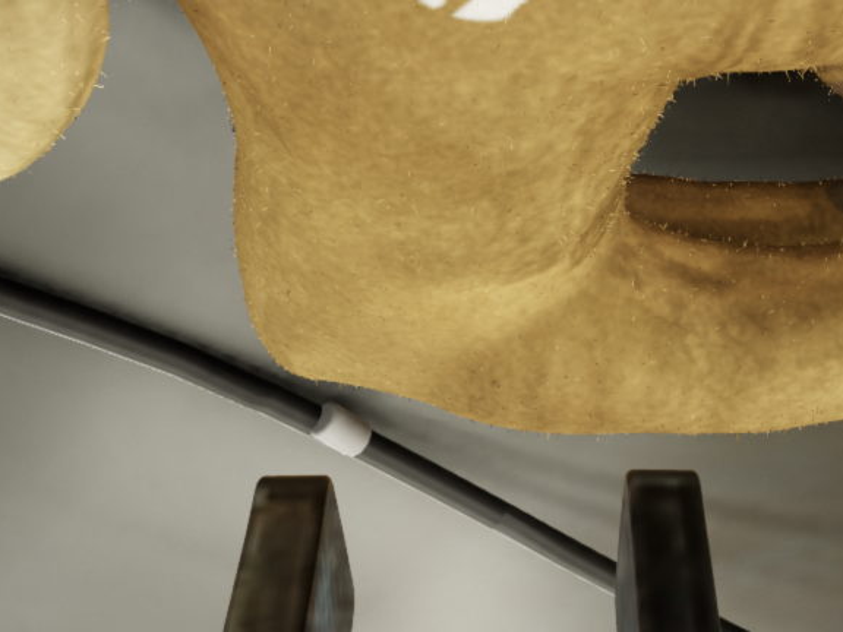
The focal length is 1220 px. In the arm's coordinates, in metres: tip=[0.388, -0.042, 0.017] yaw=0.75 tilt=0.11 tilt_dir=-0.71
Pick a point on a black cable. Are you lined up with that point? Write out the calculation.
Black cable: pixel (51, 307)
Going straight down, the gripper lands at: (488, 275)
Error right in the picture ≈ -0.084 m
Error up in the picture ≈ -0.067 m
Picture right, in the arm's axes = (cos(yaw), sin(yaw)) = (cos(0.75), sin(0.75)) = (0.732, 0.682)
Picture up, in the arm's axes = (-sin(yaw), cos(yaw)) = (-0.682, 0.732)
Move = error right * picture right + error up * picture up = -0.084 * (0.732, 0.682) + (-0.067) * (-0.682, 0.732) = (-0.016, -0.106) m
New position = tip + move = (0.388, -0.042) + (-0.016, -0.106) = (0.372, -0.148) m
Distance to move = sqrt((-0.016)^2 + (-0.106)^2) = 0.107 m
Lined up (within 0.02 m)? 0.107 >= 0.02, so no
